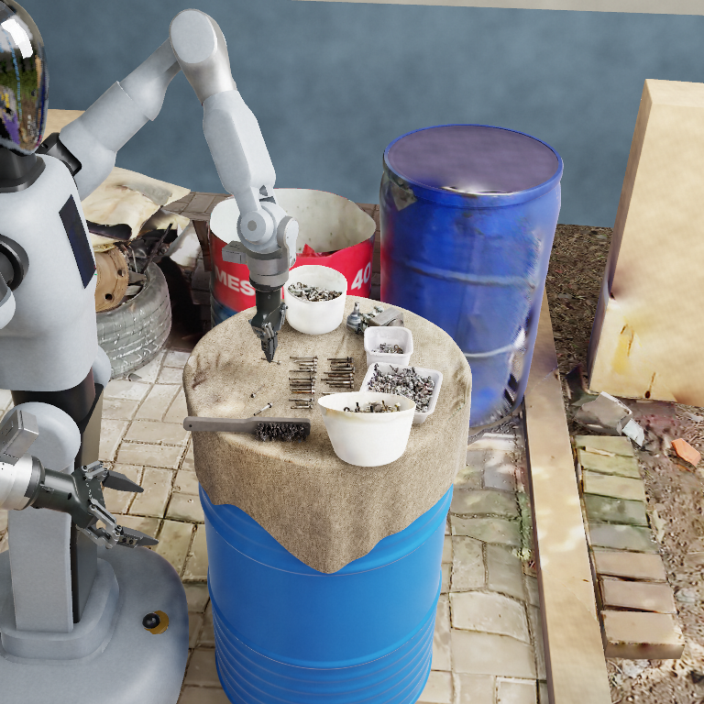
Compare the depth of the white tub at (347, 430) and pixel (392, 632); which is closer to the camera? the white tub at (347, 430)
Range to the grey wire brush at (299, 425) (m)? 1.67 m
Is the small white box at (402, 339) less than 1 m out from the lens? no
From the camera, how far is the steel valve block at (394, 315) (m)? 1.92 m
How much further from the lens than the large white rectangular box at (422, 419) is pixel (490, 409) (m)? 1.37 m
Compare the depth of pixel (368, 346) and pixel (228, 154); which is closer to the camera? pixel (228, 154)
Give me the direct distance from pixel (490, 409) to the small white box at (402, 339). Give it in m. 1.26 m
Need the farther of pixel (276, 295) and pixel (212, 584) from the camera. pixel (212, 584)
